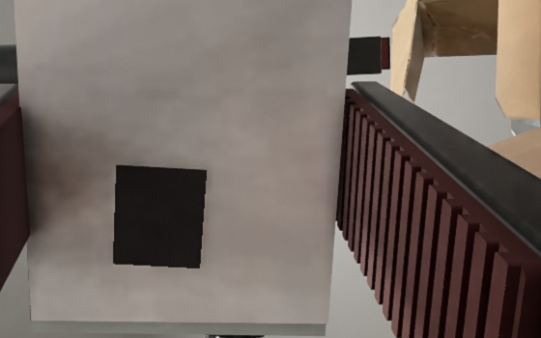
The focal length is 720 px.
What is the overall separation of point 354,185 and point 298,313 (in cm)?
2.6

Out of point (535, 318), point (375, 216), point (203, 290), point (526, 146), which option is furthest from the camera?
point (526, 146)

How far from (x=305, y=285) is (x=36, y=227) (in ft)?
0.146

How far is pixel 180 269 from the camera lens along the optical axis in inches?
4.56

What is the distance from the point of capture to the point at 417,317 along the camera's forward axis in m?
0.080

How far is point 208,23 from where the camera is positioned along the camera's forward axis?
10.5 cm

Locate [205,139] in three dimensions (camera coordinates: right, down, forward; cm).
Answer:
(-1.0, -0.5, 11.0)

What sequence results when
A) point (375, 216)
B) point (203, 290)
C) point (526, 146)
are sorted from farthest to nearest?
point (526, 146) → point (203, 290) → point (375, 216)

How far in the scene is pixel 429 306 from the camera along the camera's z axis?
0.253 feet

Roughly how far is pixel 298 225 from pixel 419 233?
39mm

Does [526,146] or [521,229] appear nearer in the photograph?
[521,229]

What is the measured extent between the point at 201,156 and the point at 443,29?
1160 mm

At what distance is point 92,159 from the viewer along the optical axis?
0.357 ft

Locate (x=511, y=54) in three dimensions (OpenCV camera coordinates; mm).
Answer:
(240, -115, 755)

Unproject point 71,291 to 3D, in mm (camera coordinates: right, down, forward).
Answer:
(-32, 20, 115)

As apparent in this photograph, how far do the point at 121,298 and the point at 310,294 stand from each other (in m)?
0.031

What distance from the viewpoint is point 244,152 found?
111 millimetres

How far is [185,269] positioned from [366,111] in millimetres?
38

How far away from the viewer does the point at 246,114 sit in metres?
0.110

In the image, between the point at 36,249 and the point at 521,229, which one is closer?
the point at 521,229

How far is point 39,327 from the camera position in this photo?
0.119m

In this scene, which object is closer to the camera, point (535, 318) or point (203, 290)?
point (535, 318)

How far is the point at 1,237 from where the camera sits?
0.094 meters
